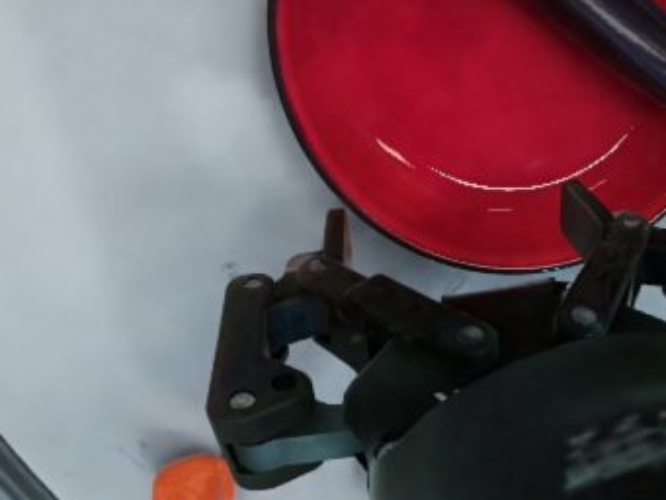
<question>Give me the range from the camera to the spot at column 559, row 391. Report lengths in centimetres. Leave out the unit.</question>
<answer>6.9</answer>
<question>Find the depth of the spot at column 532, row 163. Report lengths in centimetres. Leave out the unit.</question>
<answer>26.6</answer>
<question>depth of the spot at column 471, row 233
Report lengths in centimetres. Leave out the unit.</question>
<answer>26.5</answer>
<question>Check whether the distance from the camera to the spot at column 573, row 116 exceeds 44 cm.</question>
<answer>No</answer>
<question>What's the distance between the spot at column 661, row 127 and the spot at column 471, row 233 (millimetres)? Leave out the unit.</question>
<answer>123</answer>
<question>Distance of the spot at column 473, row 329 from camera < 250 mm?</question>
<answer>Yes</answer>
